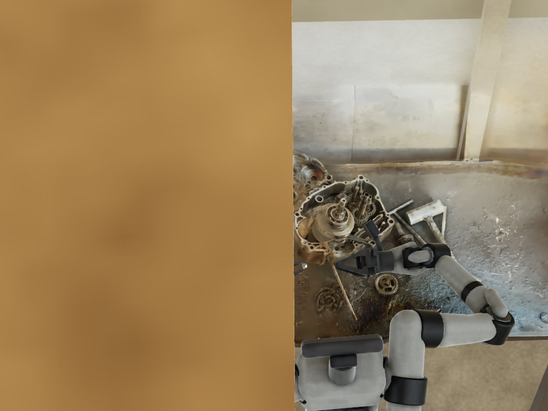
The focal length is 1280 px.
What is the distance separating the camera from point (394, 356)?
2919 mm

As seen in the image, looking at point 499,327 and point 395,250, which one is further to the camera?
point 395,250

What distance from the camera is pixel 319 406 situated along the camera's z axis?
296.1 cm

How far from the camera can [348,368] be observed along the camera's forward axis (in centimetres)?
281.4

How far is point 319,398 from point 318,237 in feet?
2.138

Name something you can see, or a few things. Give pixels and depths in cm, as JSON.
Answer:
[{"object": "hammer", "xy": [433, 210], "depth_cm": 358.4}, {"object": "steel crankshaft", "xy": [331, 228], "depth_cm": 343.6}]

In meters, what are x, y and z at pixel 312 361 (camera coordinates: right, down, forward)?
(0.089, 0.356, 2.921)

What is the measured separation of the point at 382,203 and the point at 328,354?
2.799ft

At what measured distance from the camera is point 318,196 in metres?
3.527

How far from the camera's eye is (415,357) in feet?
9.545

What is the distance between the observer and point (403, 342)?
9.536 feet

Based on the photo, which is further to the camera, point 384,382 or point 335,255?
point 335,255

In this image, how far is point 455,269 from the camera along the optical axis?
3.215 meters

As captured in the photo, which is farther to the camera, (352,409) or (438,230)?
(438,230)

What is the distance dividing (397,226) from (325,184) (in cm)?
23.4

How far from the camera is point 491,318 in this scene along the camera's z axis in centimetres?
304.3

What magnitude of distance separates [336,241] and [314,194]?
0.510 ft

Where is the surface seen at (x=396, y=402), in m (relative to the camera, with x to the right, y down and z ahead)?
(0.279, 0.449, 2.908)
